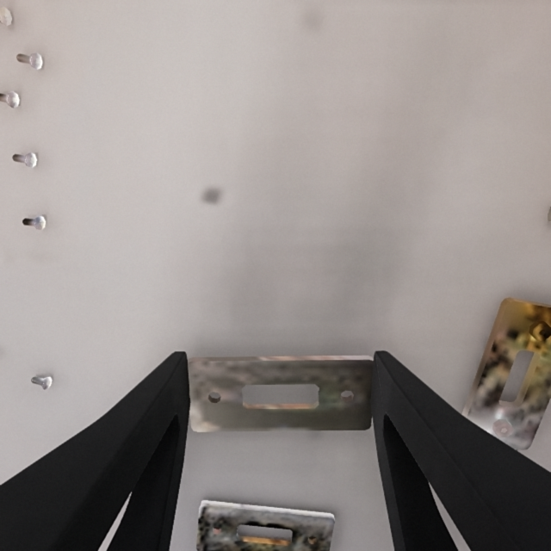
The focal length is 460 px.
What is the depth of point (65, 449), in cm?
6.7
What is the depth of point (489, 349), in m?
0.134
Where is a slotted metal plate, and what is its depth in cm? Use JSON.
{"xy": [222, 411], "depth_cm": 11.5}
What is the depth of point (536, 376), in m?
0.136
